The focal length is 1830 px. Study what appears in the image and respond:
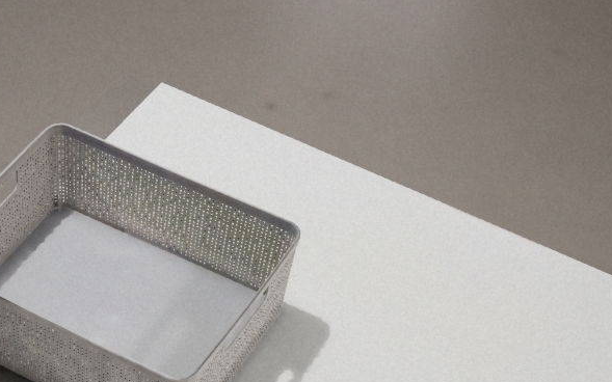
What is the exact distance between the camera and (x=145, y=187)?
7.082 feet

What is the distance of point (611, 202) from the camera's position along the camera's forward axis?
11.424 ft

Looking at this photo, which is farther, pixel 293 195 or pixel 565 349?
pixel 293 195

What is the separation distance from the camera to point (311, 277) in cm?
219.6

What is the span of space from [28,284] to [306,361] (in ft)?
1.11

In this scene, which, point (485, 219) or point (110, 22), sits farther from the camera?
point (110, 22)

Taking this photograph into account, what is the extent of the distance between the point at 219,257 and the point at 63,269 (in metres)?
0.19

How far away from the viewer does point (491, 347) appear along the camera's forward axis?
2.14m

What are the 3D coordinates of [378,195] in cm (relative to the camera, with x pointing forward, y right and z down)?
(231.4, 9.2, 0.6)

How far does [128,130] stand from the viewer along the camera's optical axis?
2.36 metres

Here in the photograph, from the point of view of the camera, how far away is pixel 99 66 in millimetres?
3637

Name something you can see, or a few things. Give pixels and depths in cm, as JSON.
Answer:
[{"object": "grey container", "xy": [71, 277], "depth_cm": 215.2}]

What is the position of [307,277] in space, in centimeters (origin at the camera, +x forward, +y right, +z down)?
(219.6, 0.1, 10.4)

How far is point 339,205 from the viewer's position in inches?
90.34

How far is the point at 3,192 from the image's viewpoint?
3347mm

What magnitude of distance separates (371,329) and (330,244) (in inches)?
5.72

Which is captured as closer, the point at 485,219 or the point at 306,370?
the point at 306,370

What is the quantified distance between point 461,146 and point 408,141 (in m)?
0.10
